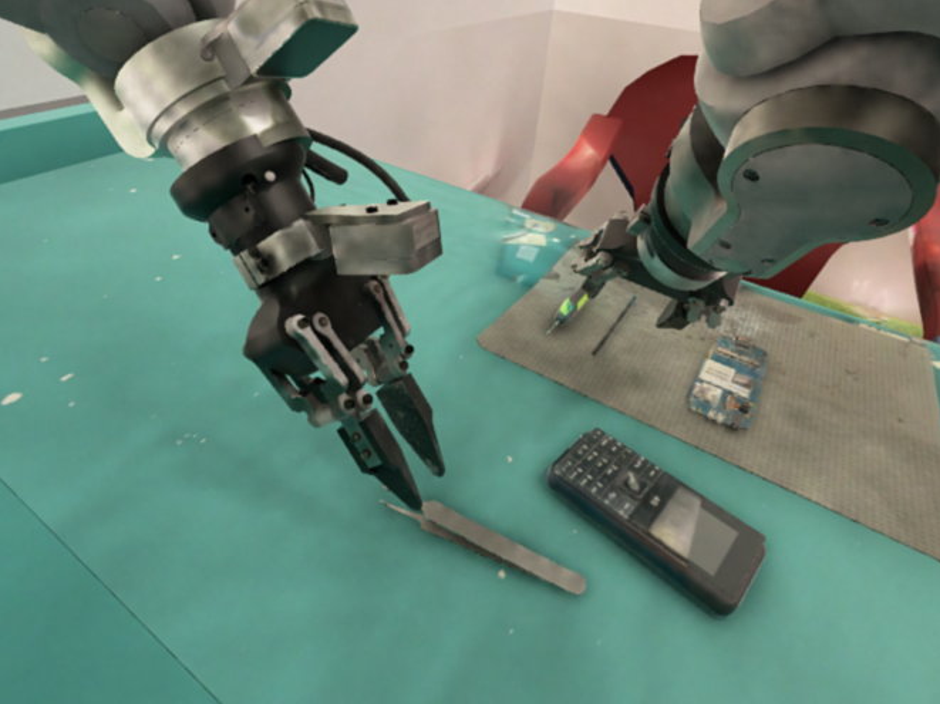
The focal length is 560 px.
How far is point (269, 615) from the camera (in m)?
0.293
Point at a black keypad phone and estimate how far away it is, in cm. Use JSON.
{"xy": [602, 468], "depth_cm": 36.7}
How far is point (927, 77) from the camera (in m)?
0.145
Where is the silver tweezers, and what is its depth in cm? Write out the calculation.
Location: (437, 516)
Edge pixels: (422, 512), (582, 593)
Size in pixels = √((582 - 422)² + (593 - 512)²) = 179 px
Physical size ≈ 10.0 cm
Depth = focal length × physical size / size in pixels = 560 × 10.0 / 179 = 31.3 cm
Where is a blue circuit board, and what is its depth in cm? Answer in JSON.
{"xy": [738, 369], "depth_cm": 48.0}
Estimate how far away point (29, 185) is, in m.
0.684
